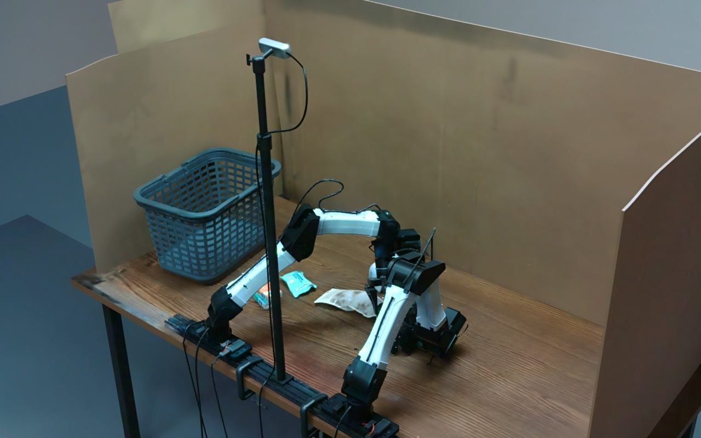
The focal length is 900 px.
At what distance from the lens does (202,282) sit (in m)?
2.75

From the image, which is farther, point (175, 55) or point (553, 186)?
point (175, 55)

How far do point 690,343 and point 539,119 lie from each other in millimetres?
693

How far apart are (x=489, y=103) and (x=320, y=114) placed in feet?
2.24

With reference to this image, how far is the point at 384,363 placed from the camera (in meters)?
2.12

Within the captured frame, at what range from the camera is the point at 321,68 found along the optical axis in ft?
9.45

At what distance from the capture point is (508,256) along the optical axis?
8.779 feet

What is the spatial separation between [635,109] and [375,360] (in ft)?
2.92

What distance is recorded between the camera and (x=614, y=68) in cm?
220.7

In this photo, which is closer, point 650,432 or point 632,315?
point 632,315

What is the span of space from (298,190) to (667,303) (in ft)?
5.16

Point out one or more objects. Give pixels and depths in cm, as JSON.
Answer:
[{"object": "mint green wipes pack", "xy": [296, 287], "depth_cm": 272.0}, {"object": "grey plastic basket", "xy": [218, 235], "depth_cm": 268.2}]

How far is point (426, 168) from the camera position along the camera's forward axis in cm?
274.6

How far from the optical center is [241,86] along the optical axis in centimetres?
299.7

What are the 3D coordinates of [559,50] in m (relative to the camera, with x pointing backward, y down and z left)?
(-2.285, -0.430, -0.534)

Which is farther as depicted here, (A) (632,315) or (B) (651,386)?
(B) (651,386)

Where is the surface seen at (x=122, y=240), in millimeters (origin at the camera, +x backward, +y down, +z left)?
(-2855, 67, 727)

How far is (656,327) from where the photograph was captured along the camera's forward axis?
1.91 metres
